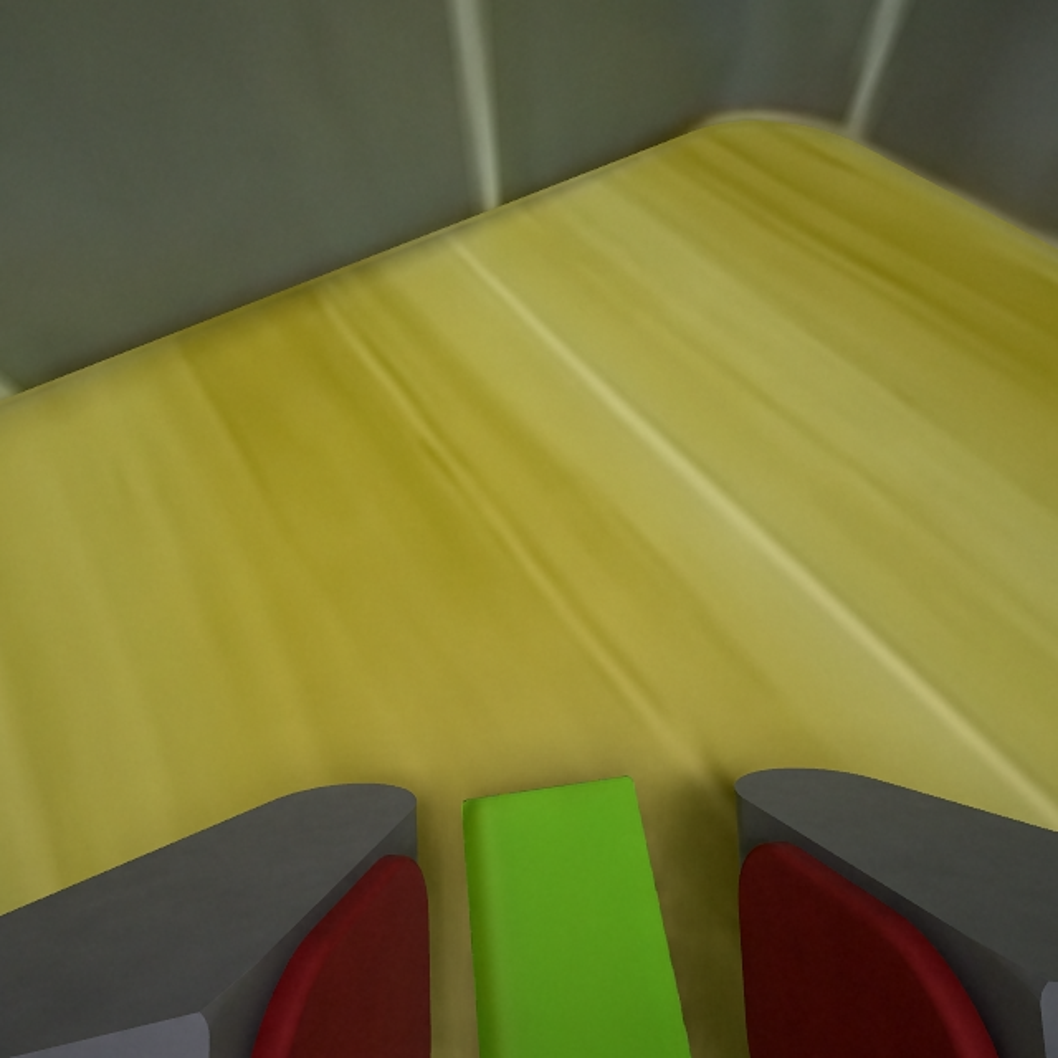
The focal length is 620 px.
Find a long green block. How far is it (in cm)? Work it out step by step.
Pixel: (534, 991)
Endpoints: (471, 944), (662, 915)
Size in pixels = √((662 − 471)² + (944 − 915)²) = 193 px
Physical size ≈ 2.8 cm
Distance from the camera = focal length × physical size ÷ size in pixels = 620 × 2.8 ÷ 193 = 9.0 cm
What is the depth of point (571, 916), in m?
0.09
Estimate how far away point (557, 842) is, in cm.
9.7
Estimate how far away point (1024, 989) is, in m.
0.04
